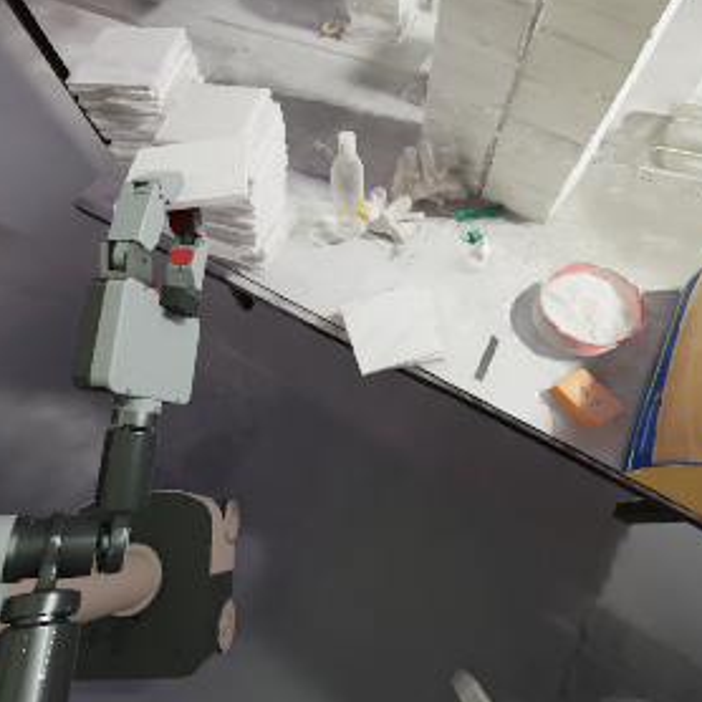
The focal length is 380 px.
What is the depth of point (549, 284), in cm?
70.7
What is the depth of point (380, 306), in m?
0.719
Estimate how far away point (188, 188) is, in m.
0.444
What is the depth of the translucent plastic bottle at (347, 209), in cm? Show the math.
Actual size ≈ 14.9 cm
Opposite edges: (346, 161), (349, 236)
Size in pixels = √((349 − 346)² + (236 − 161)²) = 75 px
Depth = focal length × actual size / size in pixels = 380 × 14.9 / 75 = 75.5 cm
